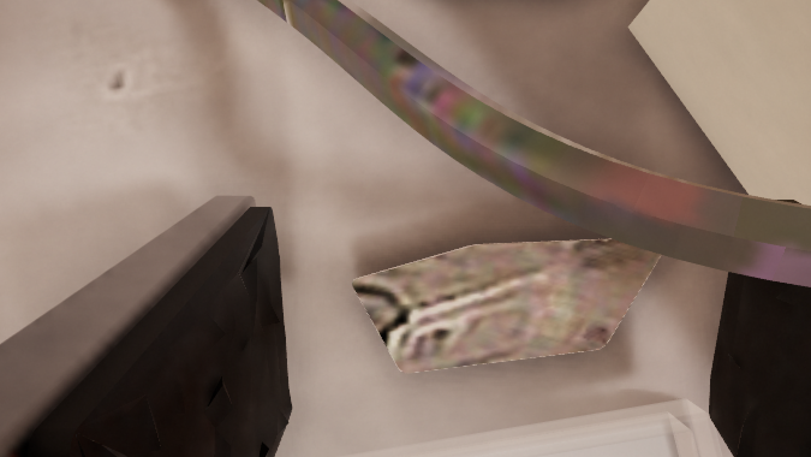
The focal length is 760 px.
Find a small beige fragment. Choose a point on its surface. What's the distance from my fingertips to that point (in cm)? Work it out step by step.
Where the fingertips would meet: at (504, 316), depth ≈ 8.0 cm
Small beige fragment: at (464, 291), depth ≈ 9.4 cm
Ahead = object depth − fingertip depth = 9.4 − 8.0 = 1.4 cm
Right of the fingertips ≈ -0.4 cm
Down from the fingertips ≈ -0.3 cm
Straight-line distance = √(ahead² + right² + down²) = √(1.4² + (-0.4)² + (-0.3)²) = 1.5 cm
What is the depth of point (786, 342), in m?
0.065
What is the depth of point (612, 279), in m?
0.094
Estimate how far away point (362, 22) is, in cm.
6.3
